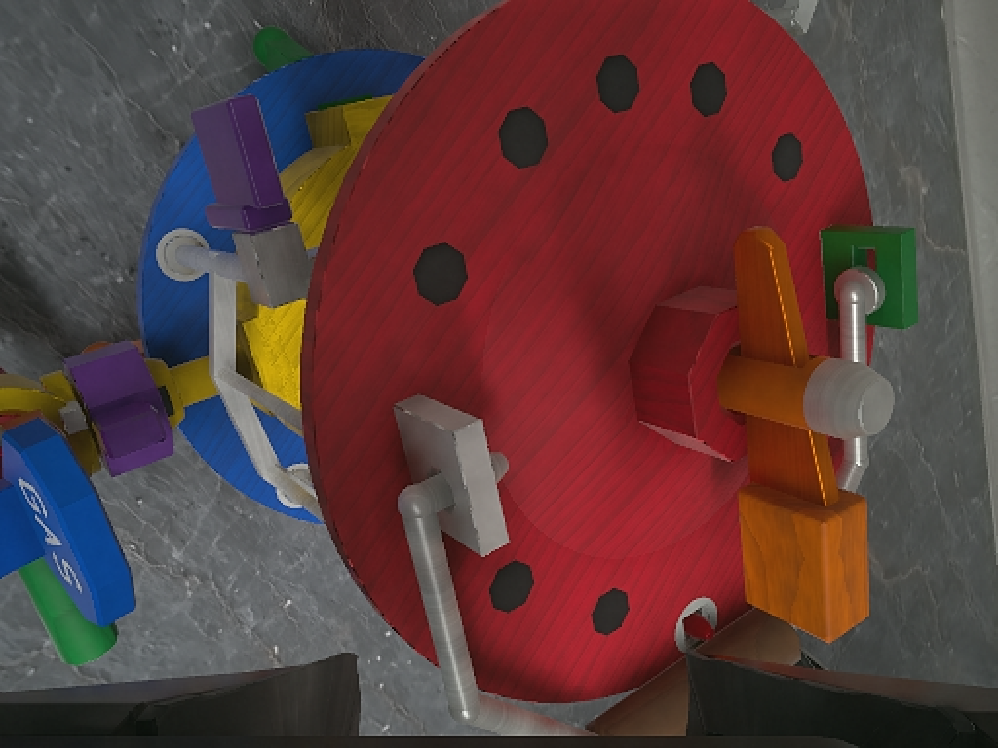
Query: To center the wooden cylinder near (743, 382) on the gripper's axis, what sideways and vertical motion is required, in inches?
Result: The alignment correction needed for the wooden cylinder near (743, 382) in the tool frame is 1.7 in to the right and 1.8 in up.
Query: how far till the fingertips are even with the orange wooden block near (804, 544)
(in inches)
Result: About 1.4 in.
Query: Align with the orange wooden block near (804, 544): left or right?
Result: Going by the photo, right.
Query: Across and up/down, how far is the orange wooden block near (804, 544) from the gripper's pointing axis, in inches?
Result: Shift 2.2 in to the right and 0.6 in up.
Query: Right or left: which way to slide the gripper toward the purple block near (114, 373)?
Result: Left, I think.
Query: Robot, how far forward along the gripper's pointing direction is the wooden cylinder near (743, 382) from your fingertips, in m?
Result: Roughly 0.039 m.
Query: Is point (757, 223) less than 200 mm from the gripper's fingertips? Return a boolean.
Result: True
